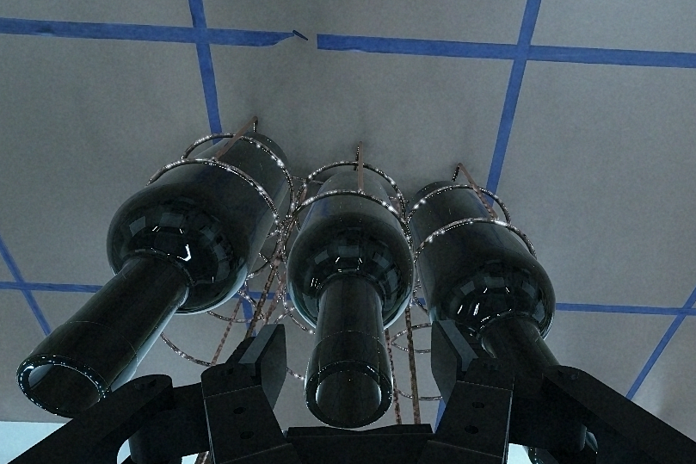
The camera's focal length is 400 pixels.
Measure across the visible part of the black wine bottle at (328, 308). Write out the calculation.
Actual size ≈ 5.4 cm
Edge pixels: (292, 301), (394, 321)
Size in the image = √((394 - 292)² + (321 - 301)²) = 104 px
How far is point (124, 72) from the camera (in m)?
0.307
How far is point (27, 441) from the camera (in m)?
0.722
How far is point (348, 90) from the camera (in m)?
0.313
